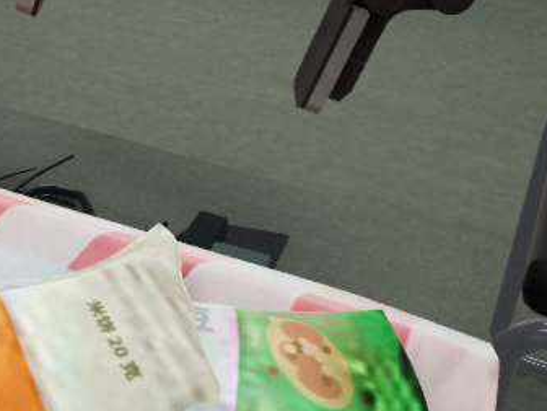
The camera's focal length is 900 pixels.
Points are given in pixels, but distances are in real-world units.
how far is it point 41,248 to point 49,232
About 0.4 in, straight-line.
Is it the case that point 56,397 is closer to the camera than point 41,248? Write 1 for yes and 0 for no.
1
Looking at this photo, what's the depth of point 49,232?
It's about 13.9 in away.
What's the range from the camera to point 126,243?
Roughly 14.0 in from the viewpoint.
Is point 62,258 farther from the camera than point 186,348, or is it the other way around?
It would be point 62,258.
